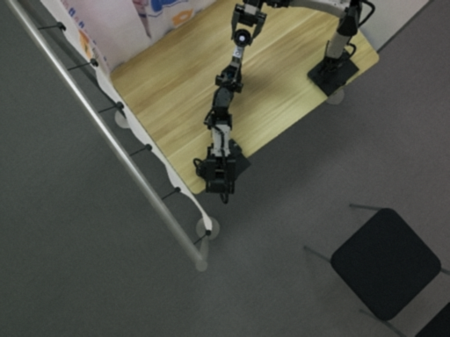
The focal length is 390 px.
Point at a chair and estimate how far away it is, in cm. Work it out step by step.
Pixel: (394, 276)
Edge pixels: (354, 292), (417, 234)
Apparent size = √((417 − 354)² + (292 − 234)²) = 86 px
Actual size ≈ 41.6 cm
Distance from the camera = focal length × actual size ÷ apparent size = 390 × 41.6 ÷ 86 = 188.7 cm
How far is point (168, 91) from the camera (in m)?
1.618
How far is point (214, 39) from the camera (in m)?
1.651
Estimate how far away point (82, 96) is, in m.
0.742
